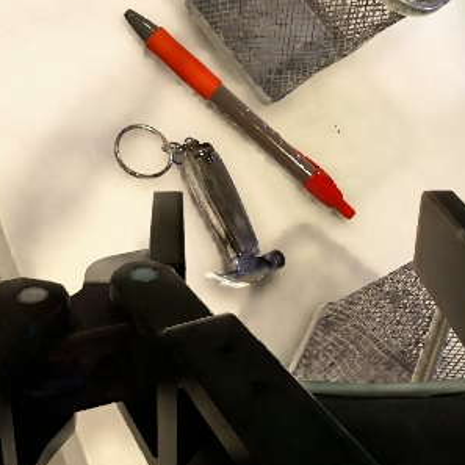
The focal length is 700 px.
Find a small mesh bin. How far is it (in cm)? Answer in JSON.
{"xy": [288, 21], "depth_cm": 36.9}
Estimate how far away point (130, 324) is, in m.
0.112
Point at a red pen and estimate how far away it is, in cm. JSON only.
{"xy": [201, 82], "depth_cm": 32.2}
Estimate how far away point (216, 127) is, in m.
0.328
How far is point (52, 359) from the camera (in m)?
0.113
